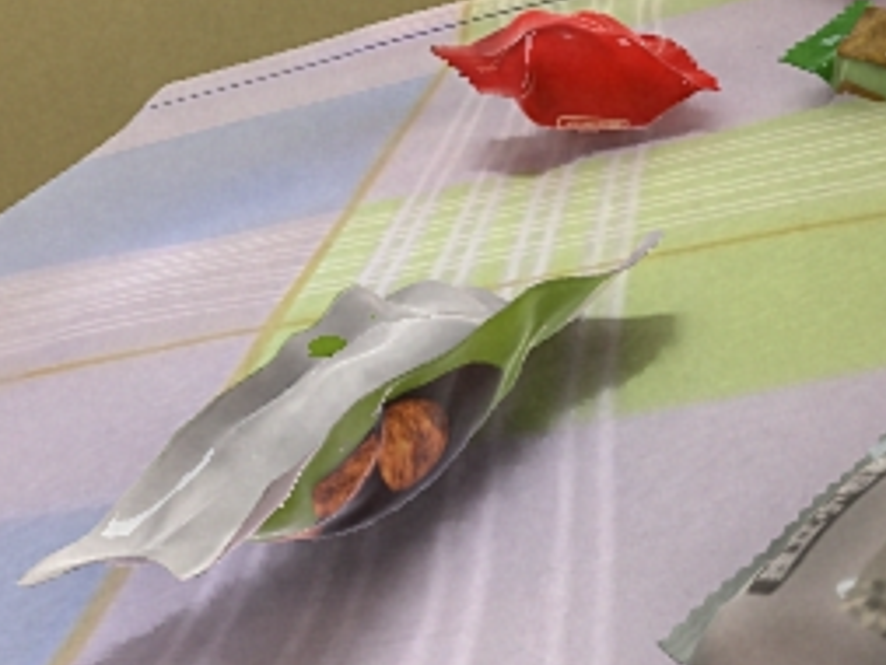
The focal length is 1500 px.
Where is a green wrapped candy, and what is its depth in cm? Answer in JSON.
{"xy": [880, 43], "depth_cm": 32.7}
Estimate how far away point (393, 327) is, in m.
0.22
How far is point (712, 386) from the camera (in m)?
0.22
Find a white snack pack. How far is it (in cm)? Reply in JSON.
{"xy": [330, 386], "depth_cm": 19.6}
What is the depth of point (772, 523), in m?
0.18
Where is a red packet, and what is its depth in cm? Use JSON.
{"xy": [590, 54], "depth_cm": 34.3}
